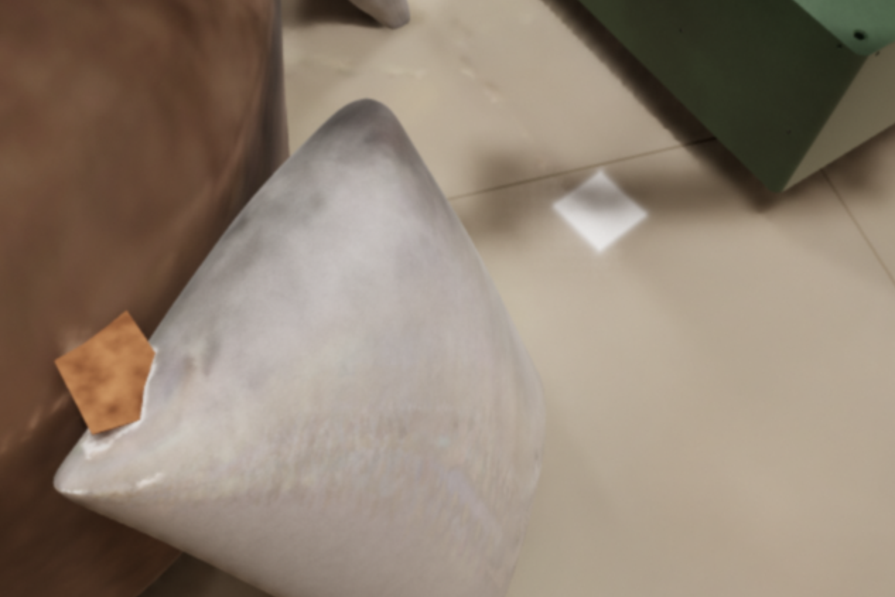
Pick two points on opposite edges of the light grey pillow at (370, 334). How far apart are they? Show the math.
Actual size ≈ 22.4 cm
Opposite edges: (231, 574), (448, 200)
Size in the image = sqrt((448 - 231)^2 + (574 - 200)^2) = 432 px
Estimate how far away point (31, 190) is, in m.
0.365
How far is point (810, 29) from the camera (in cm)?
72.1
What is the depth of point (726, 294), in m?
0.858
